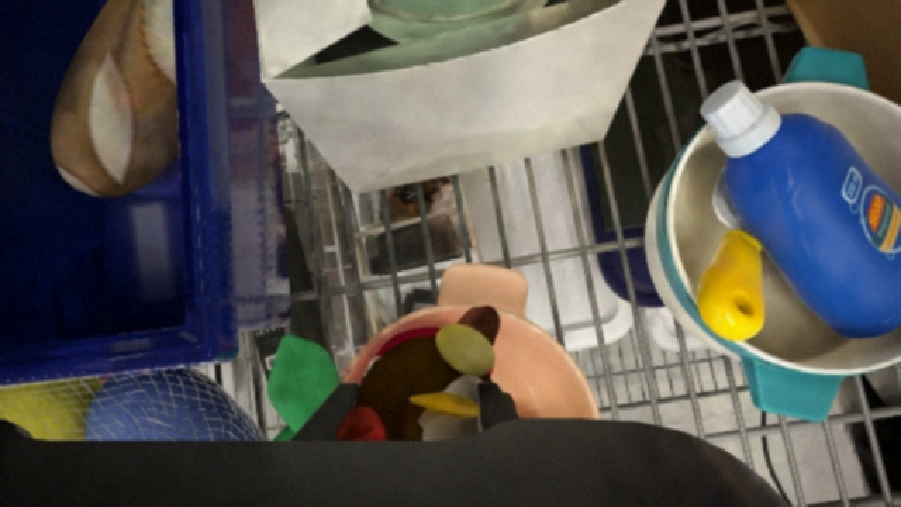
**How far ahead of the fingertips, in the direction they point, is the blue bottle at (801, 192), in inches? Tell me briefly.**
About 4.9 inches.

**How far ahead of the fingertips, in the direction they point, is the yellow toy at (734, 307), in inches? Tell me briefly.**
About 3.8 inches.

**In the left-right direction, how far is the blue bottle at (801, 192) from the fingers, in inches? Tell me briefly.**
Should be 5.8 inches right.

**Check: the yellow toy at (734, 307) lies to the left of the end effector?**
no

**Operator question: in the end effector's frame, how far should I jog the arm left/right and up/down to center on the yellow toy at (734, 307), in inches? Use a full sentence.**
It's 4.6 inches right and 1.6 inches down in the gripper's frame.

